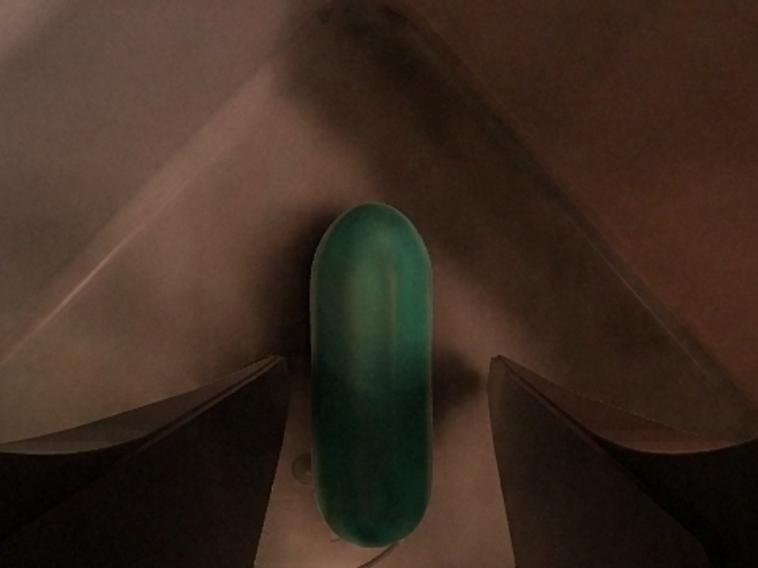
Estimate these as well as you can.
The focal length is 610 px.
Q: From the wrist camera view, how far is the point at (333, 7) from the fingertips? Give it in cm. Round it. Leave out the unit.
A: 8
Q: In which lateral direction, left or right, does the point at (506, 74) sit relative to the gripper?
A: right
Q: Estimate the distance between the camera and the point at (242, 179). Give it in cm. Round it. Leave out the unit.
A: 14
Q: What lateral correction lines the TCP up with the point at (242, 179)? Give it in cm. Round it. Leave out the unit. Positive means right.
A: -3
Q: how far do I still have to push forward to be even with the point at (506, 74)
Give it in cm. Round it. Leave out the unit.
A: 3
